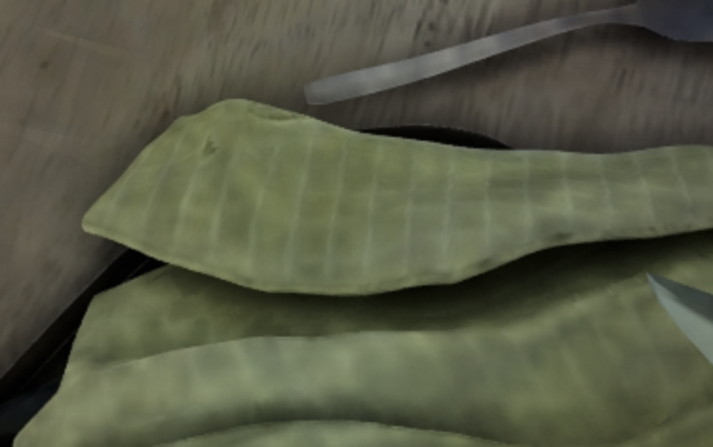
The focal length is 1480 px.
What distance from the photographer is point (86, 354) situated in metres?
0.379

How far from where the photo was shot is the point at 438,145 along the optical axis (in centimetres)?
40.4

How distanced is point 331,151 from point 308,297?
0.047 metres

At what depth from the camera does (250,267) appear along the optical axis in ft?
1.230

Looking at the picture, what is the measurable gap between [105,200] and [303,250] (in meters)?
0.058

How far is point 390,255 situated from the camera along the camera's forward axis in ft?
1.208

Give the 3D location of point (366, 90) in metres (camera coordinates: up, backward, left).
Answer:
(0.039, -0.433, -0.003)

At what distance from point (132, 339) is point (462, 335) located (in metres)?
0.090

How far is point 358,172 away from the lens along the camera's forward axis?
1.296 feet

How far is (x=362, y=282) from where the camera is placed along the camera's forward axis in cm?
36.6

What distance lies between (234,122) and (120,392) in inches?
3.69

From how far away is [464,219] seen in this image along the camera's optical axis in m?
0.370

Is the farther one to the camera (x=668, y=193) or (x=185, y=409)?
(x=668, y=193)

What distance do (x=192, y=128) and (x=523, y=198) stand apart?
94mm

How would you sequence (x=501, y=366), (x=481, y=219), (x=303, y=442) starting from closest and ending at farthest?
(x=303, y=442) → (x=501, y=366) → (x=481, y=219)

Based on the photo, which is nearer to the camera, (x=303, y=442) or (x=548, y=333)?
(x=303, y=442)

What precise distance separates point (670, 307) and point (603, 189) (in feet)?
0.771

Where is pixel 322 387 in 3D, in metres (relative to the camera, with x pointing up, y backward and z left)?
(-0.037, -0.331, 0.008)

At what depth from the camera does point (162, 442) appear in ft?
1.082

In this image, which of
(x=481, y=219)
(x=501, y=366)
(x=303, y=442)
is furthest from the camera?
(x=481, y=219)

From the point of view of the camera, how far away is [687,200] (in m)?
0.382

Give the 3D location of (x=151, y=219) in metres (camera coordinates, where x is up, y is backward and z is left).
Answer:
(0.001, -0.387, 0.054)

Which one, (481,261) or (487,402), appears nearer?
(487,402)
